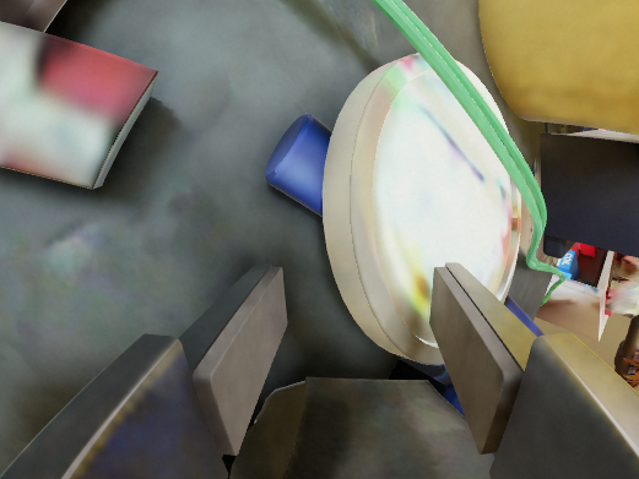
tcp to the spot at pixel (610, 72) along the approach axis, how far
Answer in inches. 1.0 in
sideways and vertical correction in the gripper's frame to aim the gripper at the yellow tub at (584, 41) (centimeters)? Right: 8.8 cm, up: 9.2 cm
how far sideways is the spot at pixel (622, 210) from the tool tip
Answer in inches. Right: 6.2 in
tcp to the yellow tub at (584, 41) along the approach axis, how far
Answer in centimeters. 2.7 cm
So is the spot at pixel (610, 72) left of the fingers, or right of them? Right
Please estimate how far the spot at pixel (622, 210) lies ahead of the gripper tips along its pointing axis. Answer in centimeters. 7.4 cm
